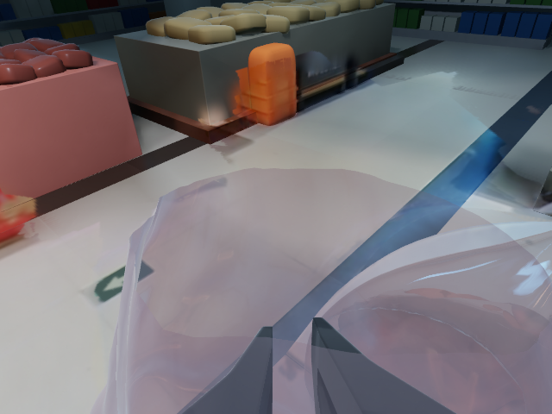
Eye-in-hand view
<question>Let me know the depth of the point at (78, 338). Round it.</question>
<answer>1.5m</answer>
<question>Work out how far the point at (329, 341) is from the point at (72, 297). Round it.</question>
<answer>1.9m</answer>
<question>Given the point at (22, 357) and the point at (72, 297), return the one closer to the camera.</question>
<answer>The point at (22, 357)</answer>
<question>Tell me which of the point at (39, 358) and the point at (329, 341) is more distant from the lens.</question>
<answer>The point at (39, 358)</answer>
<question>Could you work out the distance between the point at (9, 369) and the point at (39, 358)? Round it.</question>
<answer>0.1m</answer>
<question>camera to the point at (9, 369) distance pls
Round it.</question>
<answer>1.4m</answer>
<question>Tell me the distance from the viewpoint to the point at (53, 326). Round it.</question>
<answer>1.5m</answer>
